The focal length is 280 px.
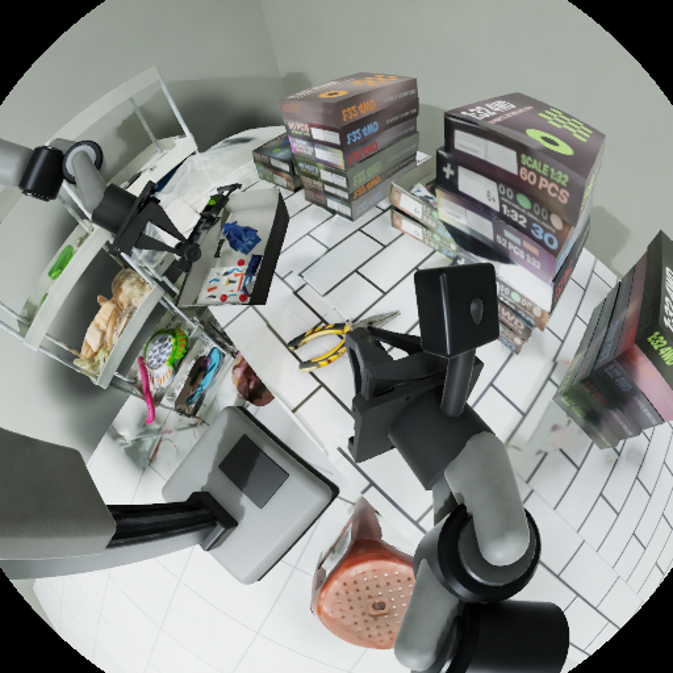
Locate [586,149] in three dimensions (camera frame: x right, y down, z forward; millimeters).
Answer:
(235, -176, 145)

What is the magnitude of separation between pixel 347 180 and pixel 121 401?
1454 millimetres

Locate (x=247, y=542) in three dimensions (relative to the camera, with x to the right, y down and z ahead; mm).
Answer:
(-273, 633, 674)

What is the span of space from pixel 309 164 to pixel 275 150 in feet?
0.491

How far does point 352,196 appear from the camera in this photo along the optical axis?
449 mm

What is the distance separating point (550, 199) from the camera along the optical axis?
16.1cm

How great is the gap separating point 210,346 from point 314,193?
35.06 inches

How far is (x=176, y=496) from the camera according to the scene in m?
0.755

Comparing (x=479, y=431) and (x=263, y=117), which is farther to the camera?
(x=263, y=117)

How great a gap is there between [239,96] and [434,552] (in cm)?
137.5

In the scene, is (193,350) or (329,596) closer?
(329,596)

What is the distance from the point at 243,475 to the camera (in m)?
0.765

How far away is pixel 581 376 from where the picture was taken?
0.848ft

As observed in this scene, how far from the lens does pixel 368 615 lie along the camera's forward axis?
36.7 centimetres

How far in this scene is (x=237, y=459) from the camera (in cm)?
78.9

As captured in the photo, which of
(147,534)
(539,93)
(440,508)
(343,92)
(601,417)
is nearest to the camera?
(440,508)

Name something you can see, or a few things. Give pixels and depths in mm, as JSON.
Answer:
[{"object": "toy box", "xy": [550, 143], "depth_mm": 147}, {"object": "open box", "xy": [259, 208], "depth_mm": 512}]

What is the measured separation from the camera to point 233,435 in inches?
32.74
